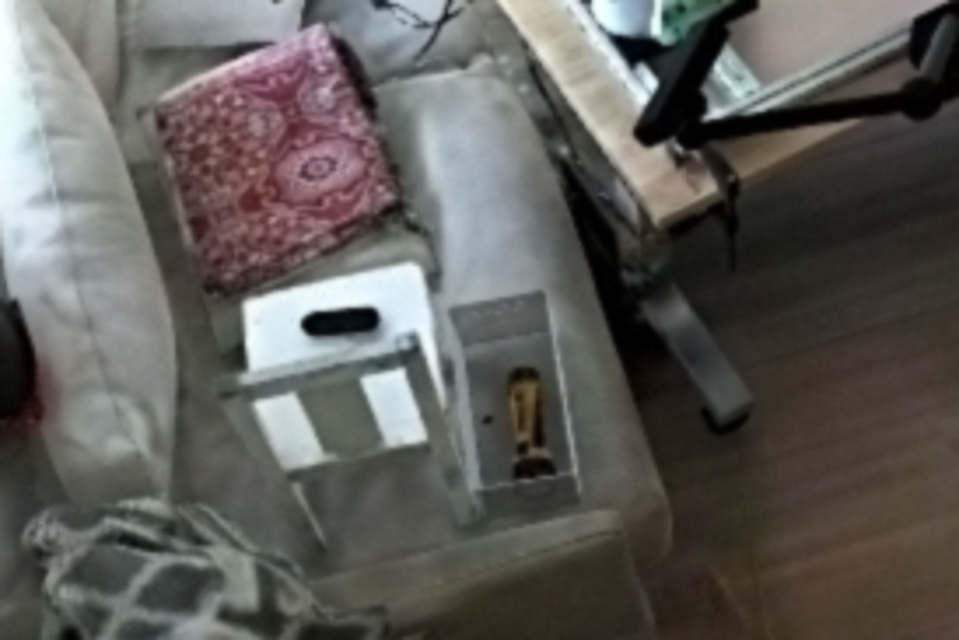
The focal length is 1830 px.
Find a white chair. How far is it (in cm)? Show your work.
Position in the image: (355, 389)
Endpoints: (238, 433), (444, 391)
Size in pixels = √((444 − 238)² + (433 − 391)²) = 210 px
Real size ≈ 27.4 cm
Depth = focal length × real size ÷ size in pixels = 1830 × 27.4 ÷ 210 = 238.8 cm
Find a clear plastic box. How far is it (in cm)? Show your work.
Position in the image: (509, 323)
Endpoints: (495, 297), (529, 513)
Size in pixels = √((529 − 495)² + (513 − 297)²) = 219 px
Real size ≈ 33.0 cm
Depth = focal length × real size ÷ size in pixels = 1830 × 33.0 ÷ 219 = 275.8 cm
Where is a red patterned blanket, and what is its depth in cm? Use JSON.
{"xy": [243, 183], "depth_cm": 297.1}
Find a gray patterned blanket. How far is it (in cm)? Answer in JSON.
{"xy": [211, 606], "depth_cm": 230.1}
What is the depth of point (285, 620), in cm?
231.3
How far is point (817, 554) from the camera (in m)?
3.05
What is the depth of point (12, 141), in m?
2.73
